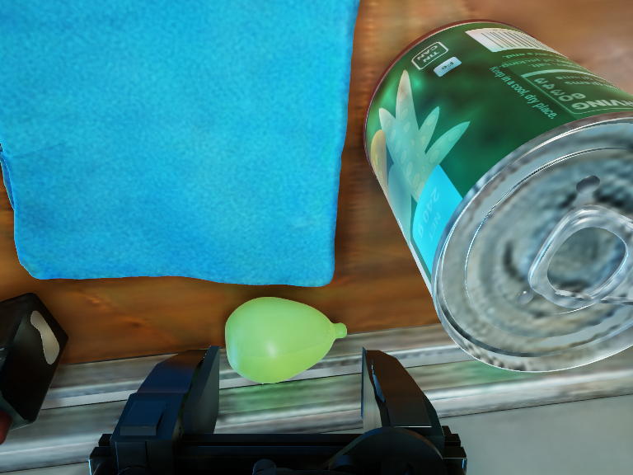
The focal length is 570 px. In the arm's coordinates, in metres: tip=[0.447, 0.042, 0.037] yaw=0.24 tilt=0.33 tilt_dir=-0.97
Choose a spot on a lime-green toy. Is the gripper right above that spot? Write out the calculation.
Lime-green toy: at (269, 322)
Going straight down, the gripper lands at: (290, 370)
Error right in the picture ~ -0.006 m
Error up in the picture ~ 0.015 m
Picture right, in the arm's axes = (cos(yaw), sin(yaw)) = (cos(0.24), sin(0.24)) = (0.971, 0.238)
Picture up, in the arm's axes = (-sin(yaw), cos(yaw)) = (-0.238, 0.971)
Move = error right * picture right + error up * picture up = -0.006 * (0.971, 0.238) + 0.015 * (-0.238, 0.971) = (-0.009, 0.013) m
Target = tip + move = (0.447, 0.042) + (-0.009, 0.013) = (0.438, 0.055) m
Distance to move = sqrt((-0.009)**2 + 0.013**2) = 0.016 m
Lined up (within 0.02 m)? 0.016 < 0.02, so yes
